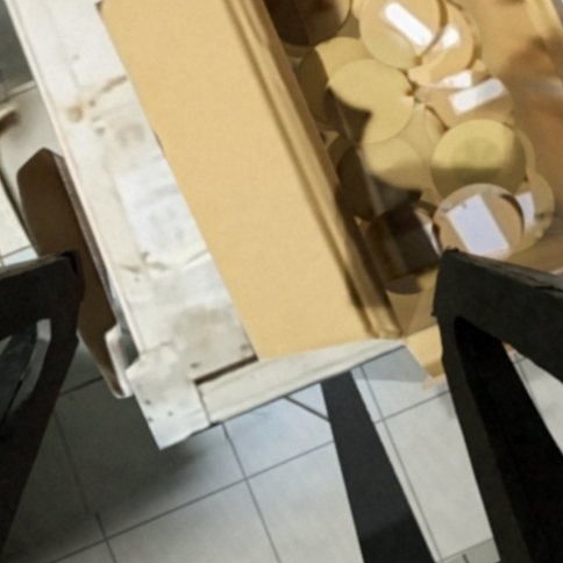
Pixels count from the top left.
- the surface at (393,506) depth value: 47 centimetres
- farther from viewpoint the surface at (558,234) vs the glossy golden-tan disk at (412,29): The surface at (558,234)
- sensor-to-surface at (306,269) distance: 23 centimetres
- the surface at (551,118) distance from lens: 23 centimetres
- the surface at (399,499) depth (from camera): 48 centimetres
